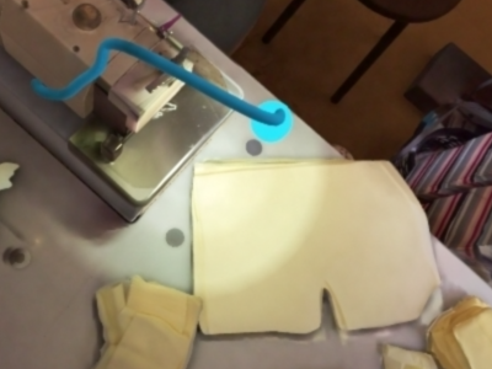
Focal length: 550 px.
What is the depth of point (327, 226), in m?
0.80
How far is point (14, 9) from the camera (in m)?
0.60
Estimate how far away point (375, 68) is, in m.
1.76
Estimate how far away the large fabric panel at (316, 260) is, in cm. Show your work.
True size ≈ 23.7 cm
Endpoints: (314, 161), (318, 327)
Size in the image = √((318 − 314)² + (327 − 161)²) = 166 px
Distance from the camera = focal length × true size / size in the image = 550 × 23.7 / 166 = 78.5 cm
